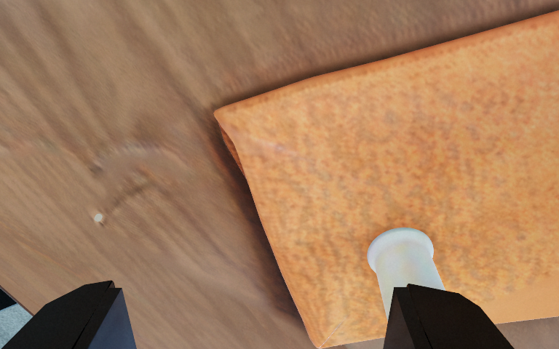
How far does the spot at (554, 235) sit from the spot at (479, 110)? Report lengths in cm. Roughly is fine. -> Estimated: 8 centimetres.
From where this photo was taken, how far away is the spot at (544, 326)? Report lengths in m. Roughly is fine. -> Roughly 0.24 metres from the viewpoint.
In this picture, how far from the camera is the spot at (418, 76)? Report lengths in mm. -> Estimated at 165 millimetres.
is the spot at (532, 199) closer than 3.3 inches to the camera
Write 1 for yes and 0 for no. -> 0
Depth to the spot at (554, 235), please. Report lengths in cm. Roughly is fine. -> Looks like 20 centimetres.
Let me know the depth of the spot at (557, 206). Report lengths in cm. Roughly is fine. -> Depth: 19 centimetres.
